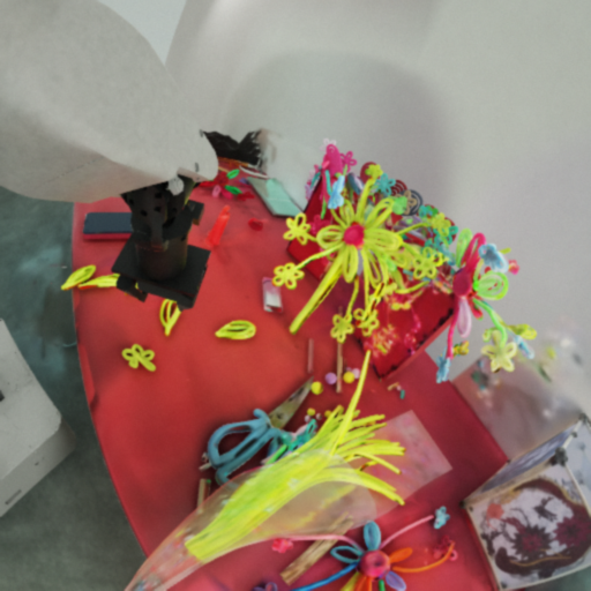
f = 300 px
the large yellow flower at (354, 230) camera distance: 42.6 centimeters
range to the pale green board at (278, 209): 79.7 centimeters
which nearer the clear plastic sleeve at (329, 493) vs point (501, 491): The clear plastic sleeve at (329, 493)
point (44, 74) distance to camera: 6.2 centimeters
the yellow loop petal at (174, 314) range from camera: 41.6 centimeters
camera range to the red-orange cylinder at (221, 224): 55.7 centimeters
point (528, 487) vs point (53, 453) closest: Point (528, 487)
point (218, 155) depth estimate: 96.9 centimeters
